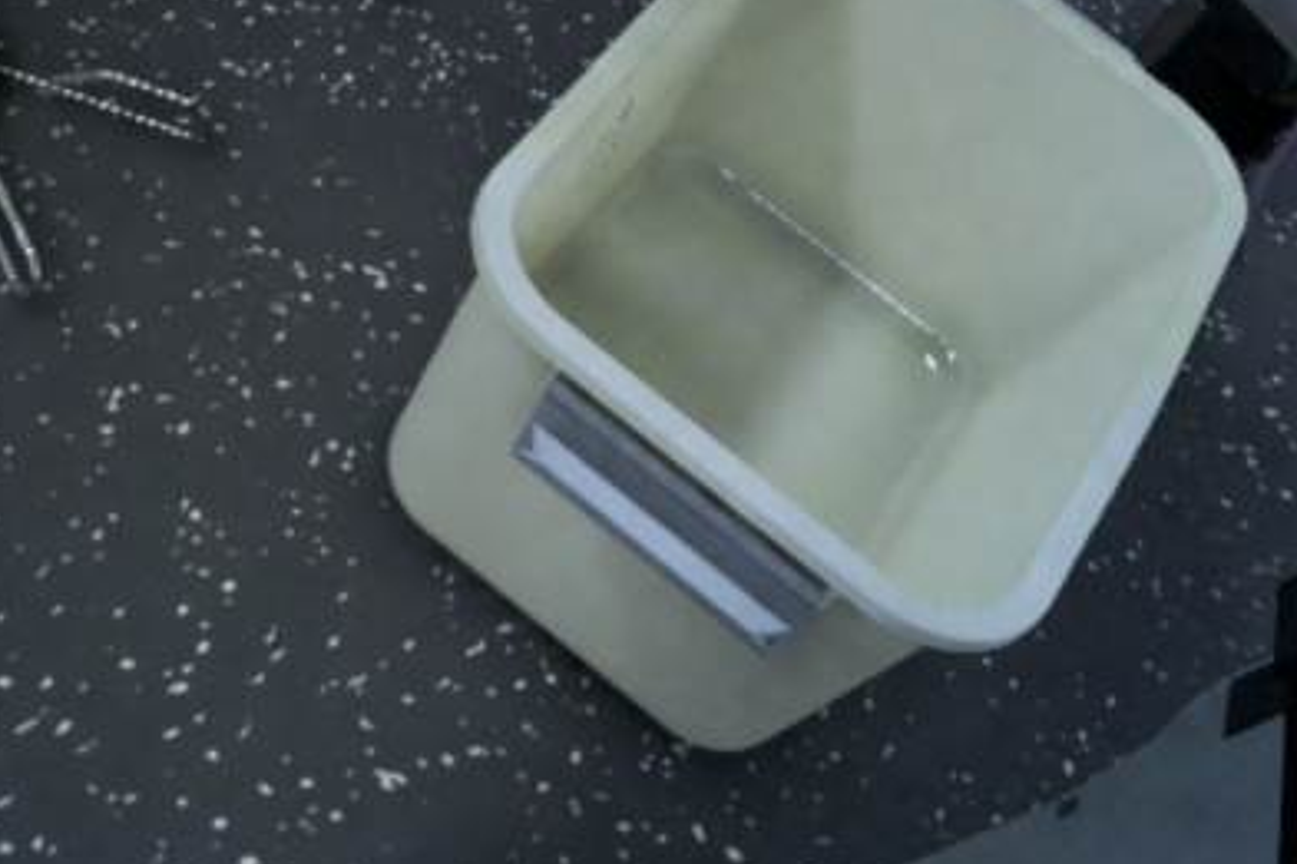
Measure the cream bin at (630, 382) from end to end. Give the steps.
Actual span ~ 29.2 cm
Edge pixels: (562, 643), (1078, 13)
Span in the image = sqrt((1078 - 562)**2 + (643 - 13)**2) = 814 px
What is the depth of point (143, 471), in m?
0.65
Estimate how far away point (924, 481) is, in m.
0.75
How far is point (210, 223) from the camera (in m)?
0.72
